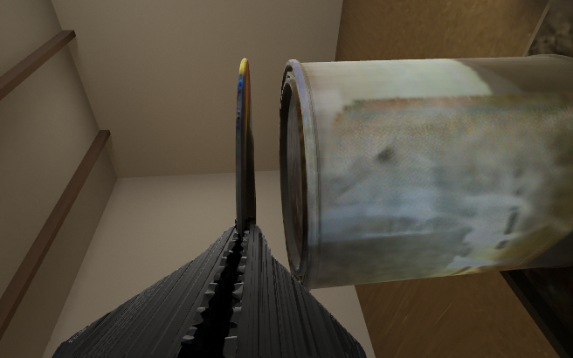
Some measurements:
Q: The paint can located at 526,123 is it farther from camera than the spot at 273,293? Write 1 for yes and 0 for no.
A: 1
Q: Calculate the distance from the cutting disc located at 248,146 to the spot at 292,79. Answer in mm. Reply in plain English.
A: Straight line: 35 millimeters.
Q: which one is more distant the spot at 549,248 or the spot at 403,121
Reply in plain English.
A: Probably the spot at 549,248.
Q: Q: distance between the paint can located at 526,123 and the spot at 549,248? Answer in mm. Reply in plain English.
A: Just about 54 millimeters.
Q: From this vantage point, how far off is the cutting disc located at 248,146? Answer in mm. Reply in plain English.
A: Close to 136 millimeters.
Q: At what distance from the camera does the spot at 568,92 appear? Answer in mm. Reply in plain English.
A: Close to 133 millimeters.
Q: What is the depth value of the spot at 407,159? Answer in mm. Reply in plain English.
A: Estimated at 116 millimeters.
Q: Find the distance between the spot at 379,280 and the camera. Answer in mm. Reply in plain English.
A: Looks like 144 millimeters.
